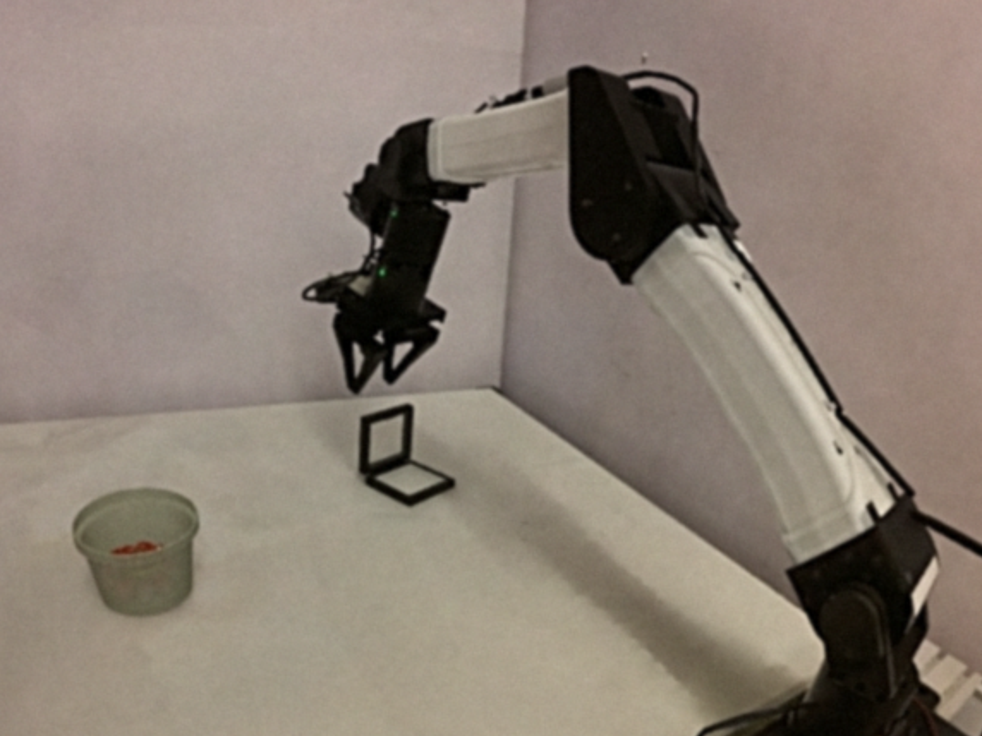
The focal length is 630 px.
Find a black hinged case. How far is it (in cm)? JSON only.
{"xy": [387, 479], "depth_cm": 67.0}
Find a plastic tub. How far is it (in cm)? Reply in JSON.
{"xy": [98, 522], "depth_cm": 45.5}
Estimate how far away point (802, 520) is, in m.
0.294
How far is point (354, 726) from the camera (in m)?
0.353
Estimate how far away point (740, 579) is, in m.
0.524
